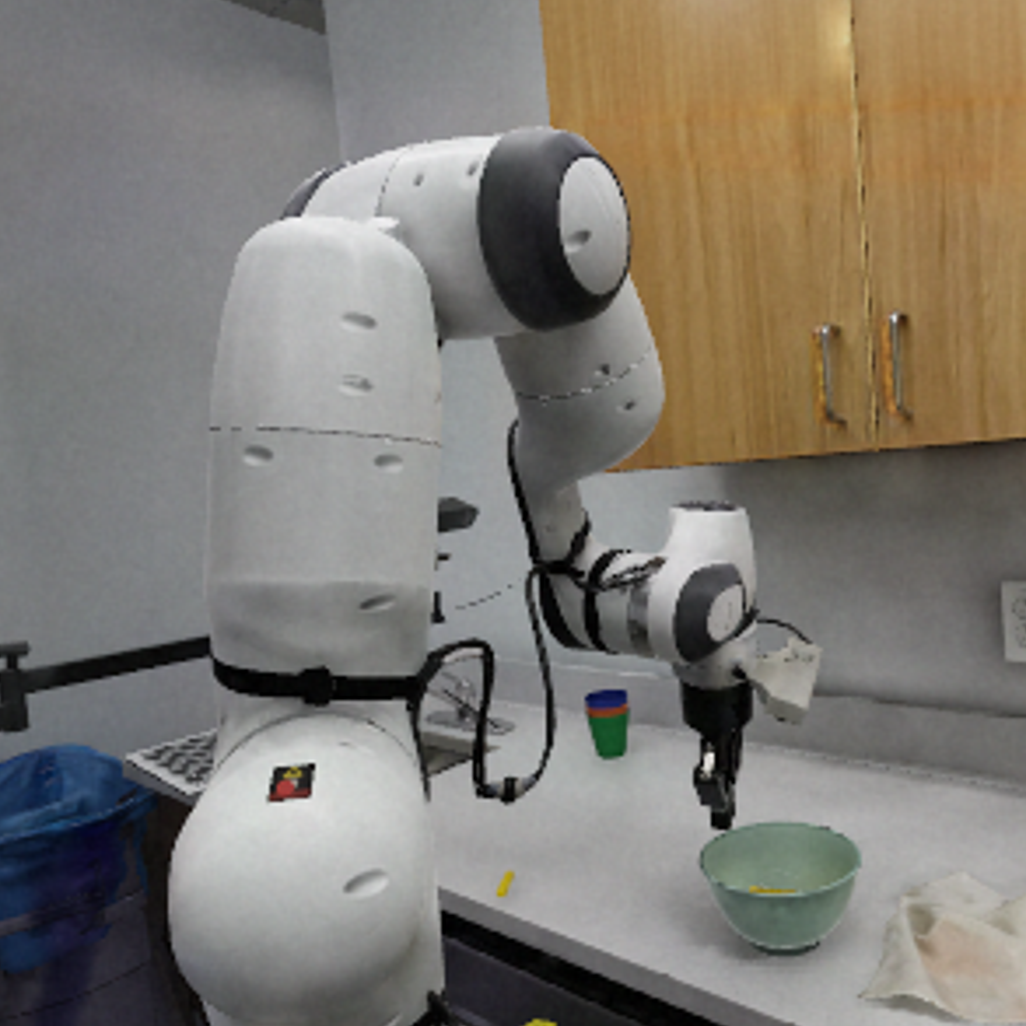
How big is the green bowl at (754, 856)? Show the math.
Actual span ≈ 14.2 cm
Edges: (707, 889), (853, 889)
Span in pixels = 853 - 707 = 146 px
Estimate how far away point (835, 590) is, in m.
1.399
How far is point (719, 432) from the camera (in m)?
1.078
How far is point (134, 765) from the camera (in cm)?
165.9
